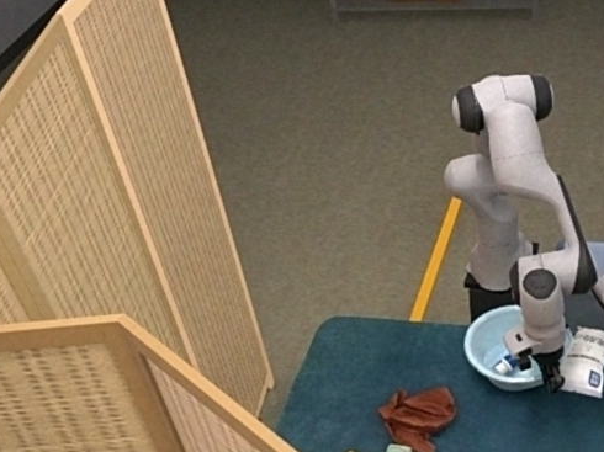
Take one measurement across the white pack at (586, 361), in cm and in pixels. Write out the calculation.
Actual span ≈ 9.0 cm
Opposite edges: (565, 353), (602, 367)
Apparent span = √((602 − 565)² + (367 − 353)²) = 40 px
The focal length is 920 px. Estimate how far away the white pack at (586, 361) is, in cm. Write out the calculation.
Depth = focal length × actual span / apparent span = 920 × 9.0 / 40 = 207.0 cm
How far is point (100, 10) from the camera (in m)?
2.095
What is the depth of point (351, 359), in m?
2.382
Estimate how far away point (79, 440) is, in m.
1.357
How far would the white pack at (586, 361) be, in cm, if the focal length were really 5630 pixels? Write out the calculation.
Depth = focal length × actual span / apparent span = 5630 × 9.0 / 40 = 1266.8 cm
